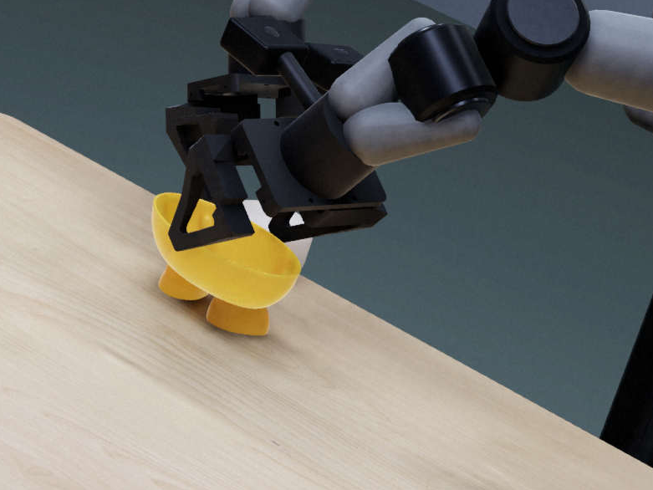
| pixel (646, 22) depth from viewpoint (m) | 1.46 |
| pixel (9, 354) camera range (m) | 1.44 |
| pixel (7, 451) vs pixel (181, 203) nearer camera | pixel (7, 451) |
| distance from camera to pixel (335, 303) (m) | 1.67 |
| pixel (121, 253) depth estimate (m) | 1.64 |
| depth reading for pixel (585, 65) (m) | 1.45 |
